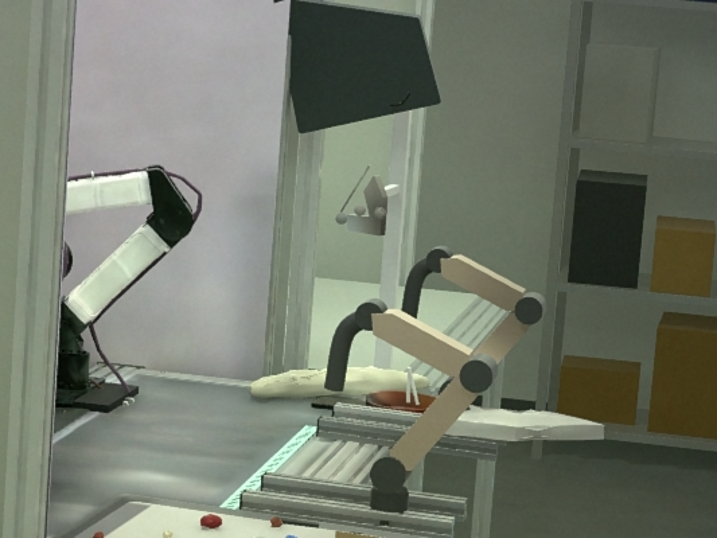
Pixel (168, 420) is at a depth of 381 cm.
Pixel (179, 334) has a depth from the camera of 421 cm.
The estimated distance from pixel (160, 222) to pixel (187, 166) is 33 cm.
In camera coordinates, pixel (187, 166) has a depth of 417 cm.
